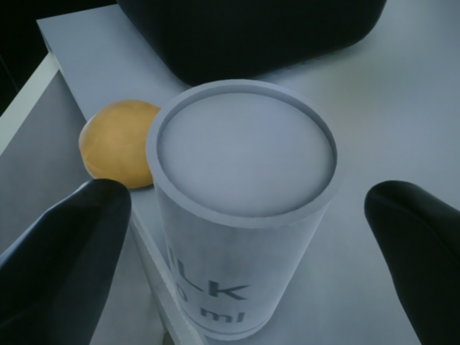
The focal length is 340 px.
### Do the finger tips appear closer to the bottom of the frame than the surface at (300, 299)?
no

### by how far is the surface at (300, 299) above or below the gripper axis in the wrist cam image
down: 7.4 centimetres

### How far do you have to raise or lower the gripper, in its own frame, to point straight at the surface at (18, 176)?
down: 7.0 centimetres

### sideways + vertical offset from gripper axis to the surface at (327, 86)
right: 7.7 centimetres and down: 1.9 centimetres

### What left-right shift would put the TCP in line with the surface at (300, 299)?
right: 2.8 centimetres

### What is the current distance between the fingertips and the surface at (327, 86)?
19.0 centimetres

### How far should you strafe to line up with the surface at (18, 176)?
left: 15.6 centimetres

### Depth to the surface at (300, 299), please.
16.0 centimetres

